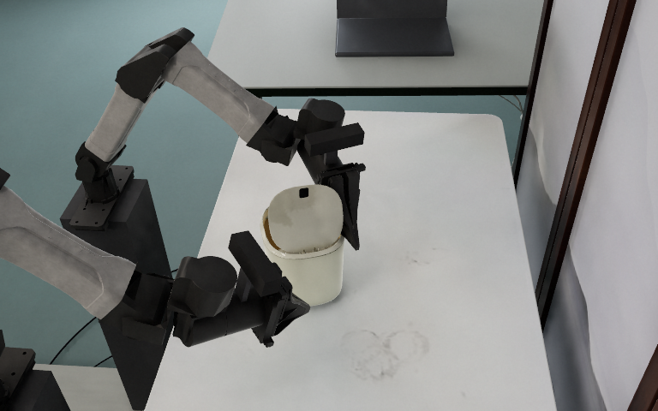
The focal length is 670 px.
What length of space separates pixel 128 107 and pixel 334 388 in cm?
60.2

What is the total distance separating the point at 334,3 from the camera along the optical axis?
6.796 ft

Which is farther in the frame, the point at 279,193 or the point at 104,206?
the point at 104,206

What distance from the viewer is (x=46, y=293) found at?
217.8 centimetres

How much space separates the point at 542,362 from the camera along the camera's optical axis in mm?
1056

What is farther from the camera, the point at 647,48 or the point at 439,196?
the point at 439,196

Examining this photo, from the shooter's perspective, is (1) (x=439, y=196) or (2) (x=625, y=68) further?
(1) (x=439, y=196)

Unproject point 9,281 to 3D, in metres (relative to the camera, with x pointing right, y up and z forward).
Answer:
(-1.063, -0.253, 2.224)

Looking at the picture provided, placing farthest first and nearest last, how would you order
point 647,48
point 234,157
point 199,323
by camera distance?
point 234,157, point 647,48, point 199,323

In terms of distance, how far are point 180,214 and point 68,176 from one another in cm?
54.4

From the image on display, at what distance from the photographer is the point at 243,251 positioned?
0.830 meters

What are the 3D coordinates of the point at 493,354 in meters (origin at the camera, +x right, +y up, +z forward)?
(0.263, -0.238, 1.071)

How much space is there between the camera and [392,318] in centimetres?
113.3

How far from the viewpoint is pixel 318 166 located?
3.575 ft

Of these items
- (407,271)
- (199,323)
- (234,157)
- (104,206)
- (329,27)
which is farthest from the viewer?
(329,27)

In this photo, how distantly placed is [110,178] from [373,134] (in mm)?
594

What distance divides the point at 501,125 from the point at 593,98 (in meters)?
0.467

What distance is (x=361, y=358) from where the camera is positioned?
1.072 metres

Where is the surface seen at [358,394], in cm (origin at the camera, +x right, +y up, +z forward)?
(4.5, -28.9, 102.1)

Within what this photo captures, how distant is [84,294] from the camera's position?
0.795 meters

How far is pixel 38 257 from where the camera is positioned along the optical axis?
76.4 cm

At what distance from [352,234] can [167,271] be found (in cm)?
70.6

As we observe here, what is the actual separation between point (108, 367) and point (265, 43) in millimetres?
1041
